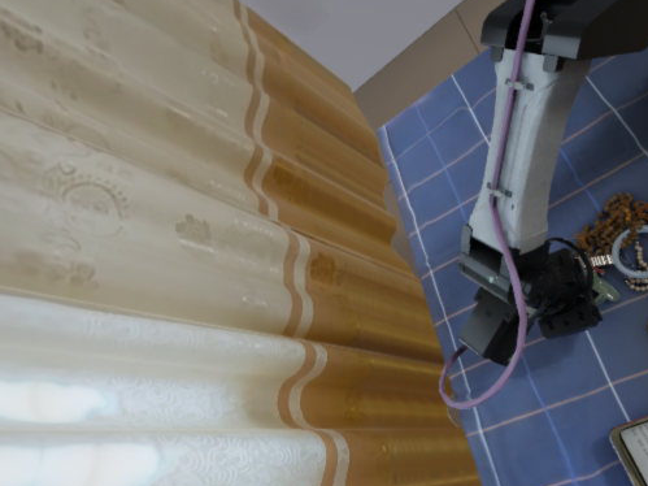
**Question:** Depth reading at the spot at [581, 320] (cm)? Return JSON.
**Answer:** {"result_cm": 56.2}

**Question:** The spot at [514, 339] vs the brown wooden prayer beads seen at [631, 224]: is the first one nearer the camera? Return JSON.
**Answer:** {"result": true}

**Question:** Depth check: is the spot at [509, 239] in front of the spot at [581, 283] from the camera's point of view? Return JSON.
**Answer:** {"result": true}

**Question:** Measure the brown wooden prayer beads seen at [631, 224] to the spot at [581, 320], straight line. Give it in cm. Return JSON.
**Answer:** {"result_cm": 18.5}

